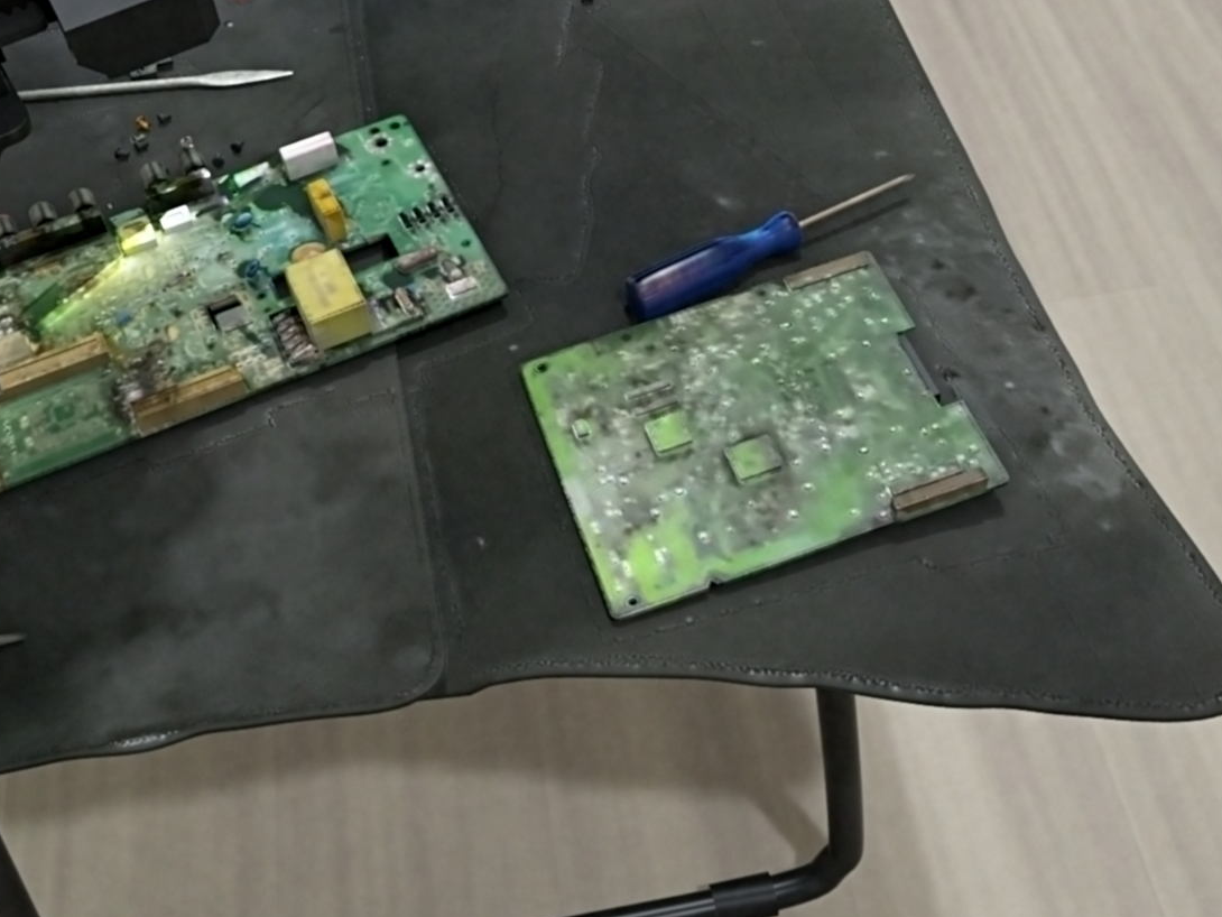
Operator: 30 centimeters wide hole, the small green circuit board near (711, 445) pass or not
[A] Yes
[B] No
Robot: [A] Yes
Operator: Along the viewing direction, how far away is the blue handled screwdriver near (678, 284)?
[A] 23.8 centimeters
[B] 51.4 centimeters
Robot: [B] 51.4 centimeters
